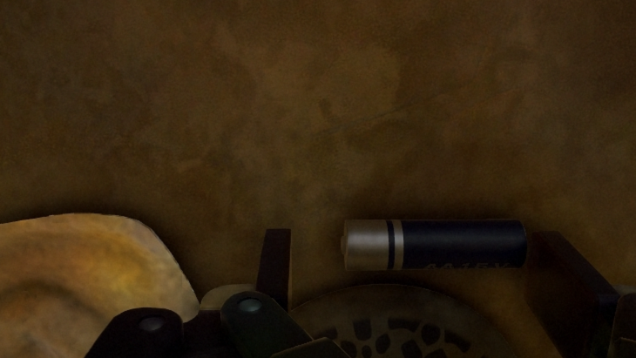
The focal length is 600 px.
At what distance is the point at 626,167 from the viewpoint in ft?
0.568

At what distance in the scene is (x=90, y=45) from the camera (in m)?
0.159

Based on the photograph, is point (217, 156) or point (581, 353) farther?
point (217, 156)

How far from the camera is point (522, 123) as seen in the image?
0.552 ft

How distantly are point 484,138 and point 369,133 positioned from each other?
0.107ft

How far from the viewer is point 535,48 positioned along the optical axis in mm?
163

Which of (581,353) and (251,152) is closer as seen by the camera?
(581,353)

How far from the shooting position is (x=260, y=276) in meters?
0.136

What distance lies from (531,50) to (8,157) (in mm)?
146

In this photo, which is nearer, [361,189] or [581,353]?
[581,353]

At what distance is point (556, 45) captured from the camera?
0.534 ft

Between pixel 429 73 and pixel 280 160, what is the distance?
1.87 inches

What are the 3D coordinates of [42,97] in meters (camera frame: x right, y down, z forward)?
(-0.074, -0.022, 0.162)

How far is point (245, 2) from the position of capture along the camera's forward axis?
0.514ft

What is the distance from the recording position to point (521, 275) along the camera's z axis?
0.182m

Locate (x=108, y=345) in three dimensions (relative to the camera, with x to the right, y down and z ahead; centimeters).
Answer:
(-3.7, 2.9, 10.6)

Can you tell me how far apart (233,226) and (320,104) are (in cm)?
4.3
